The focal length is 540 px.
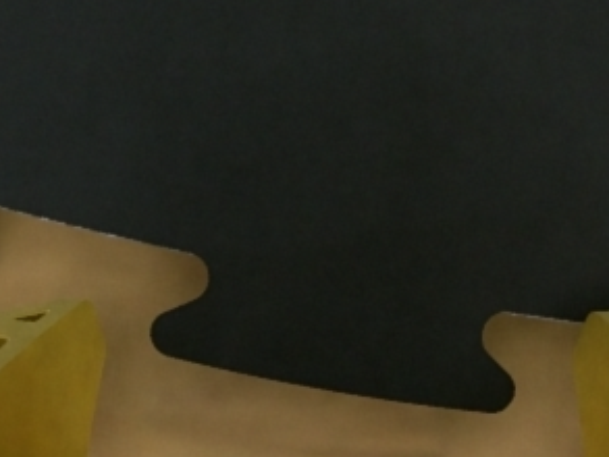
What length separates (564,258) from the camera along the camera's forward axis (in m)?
0.096

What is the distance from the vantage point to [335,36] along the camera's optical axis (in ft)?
0.331

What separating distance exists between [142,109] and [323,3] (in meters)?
0.041

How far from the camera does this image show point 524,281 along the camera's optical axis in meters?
0.095

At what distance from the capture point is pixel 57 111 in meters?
0.099

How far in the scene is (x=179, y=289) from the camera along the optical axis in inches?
4.77

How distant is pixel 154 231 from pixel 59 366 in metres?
0.030

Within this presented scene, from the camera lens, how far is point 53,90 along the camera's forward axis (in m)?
0.100

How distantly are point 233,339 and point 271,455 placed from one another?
0.126ft

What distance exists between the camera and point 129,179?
0.098 meters

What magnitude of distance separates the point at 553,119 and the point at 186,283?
0.284 ft

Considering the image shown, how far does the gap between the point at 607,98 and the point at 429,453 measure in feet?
0.286

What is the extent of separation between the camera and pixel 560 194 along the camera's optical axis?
0.319 ft

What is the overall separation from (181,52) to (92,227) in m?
0.038

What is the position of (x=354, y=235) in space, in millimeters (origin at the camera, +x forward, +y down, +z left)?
(96, 1, -9)

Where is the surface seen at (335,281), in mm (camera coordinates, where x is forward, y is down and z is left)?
(96, 9, -5)

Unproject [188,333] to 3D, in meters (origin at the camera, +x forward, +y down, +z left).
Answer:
(0.095, 0.019, 0.021)

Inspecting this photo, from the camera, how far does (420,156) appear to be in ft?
0.322
